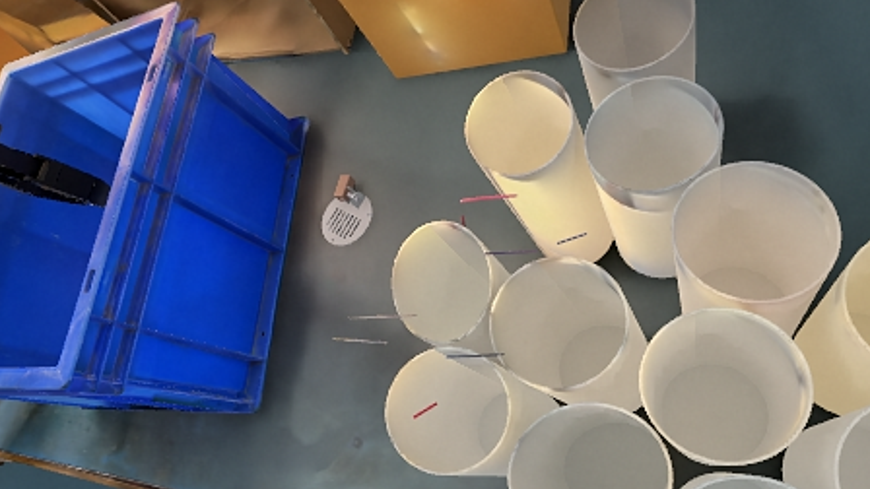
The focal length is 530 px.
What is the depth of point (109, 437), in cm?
69.9
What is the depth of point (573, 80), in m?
0.603
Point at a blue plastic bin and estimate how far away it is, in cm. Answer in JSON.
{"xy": [214, 175], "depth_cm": 60.2}
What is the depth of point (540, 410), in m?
0.399
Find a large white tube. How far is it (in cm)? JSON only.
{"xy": [634, 134], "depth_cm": 42.2}
